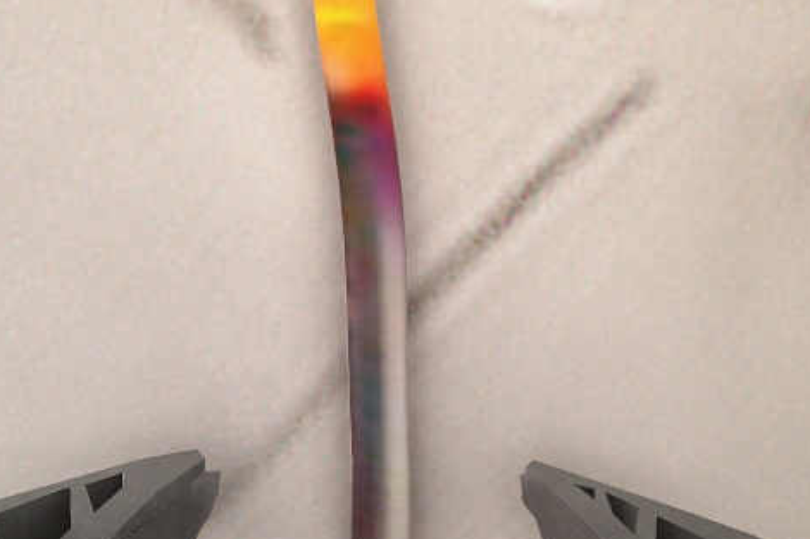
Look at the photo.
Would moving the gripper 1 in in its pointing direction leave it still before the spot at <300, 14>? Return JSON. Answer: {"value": false}
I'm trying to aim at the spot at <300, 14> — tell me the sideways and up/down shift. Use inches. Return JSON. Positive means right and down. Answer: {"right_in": -0.4, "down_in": -3.1}
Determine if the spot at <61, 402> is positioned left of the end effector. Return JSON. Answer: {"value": true}
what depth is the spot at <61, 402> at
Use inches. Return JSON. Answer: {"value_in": 5.1}
